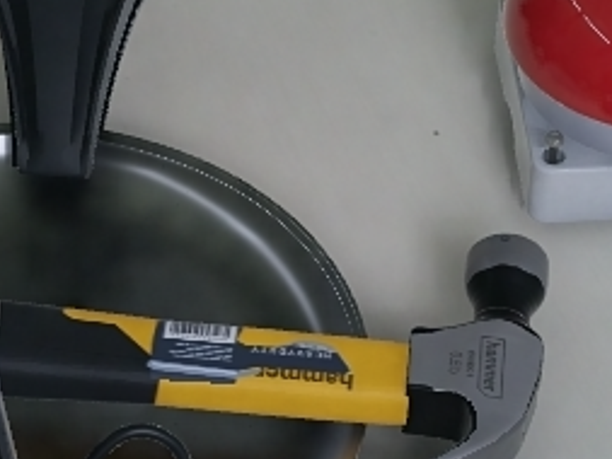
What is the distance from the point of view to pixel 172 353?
1.005 meters

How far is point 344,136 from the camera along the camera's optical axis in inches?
43.94

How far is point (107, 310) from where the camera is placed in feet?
3.475

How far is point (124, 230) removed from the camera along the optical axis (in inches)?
42.53

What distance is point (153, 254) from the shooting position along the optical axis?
3.524 ft

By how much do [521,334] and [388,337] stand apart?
56 millimetres

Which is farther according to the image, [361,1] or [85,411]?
[361,1]

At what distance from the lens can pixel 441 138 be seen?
3.663ft

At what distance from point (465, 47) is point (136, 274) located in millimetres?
142

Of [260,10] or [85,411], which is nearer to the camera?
[85,411]

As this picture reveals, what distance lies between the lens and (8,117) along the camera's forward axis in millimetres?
1119

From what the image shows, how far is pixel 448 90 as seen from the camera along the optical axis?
3.714 ft

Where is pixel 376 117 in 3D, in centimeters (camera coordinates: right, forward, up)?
(2.1, 112.3, 3.4)

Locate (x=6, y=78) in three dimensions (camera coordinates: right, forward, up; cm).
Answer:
(-9.1, 113.1, 4.6)

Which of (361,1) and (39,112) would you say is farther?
(361,1)

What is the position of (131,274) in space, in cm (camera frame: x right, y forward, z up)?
(-5.0, 106.9, -1.3)

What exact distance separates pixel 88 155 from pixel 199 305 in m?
0.056

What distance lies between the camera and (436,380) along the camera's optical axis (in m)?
0.999

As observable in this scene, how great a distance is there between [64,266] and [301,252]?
0.226ft

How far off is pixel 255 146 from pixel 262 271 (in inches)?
2.34

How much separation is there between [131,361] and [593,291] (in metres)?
0.148
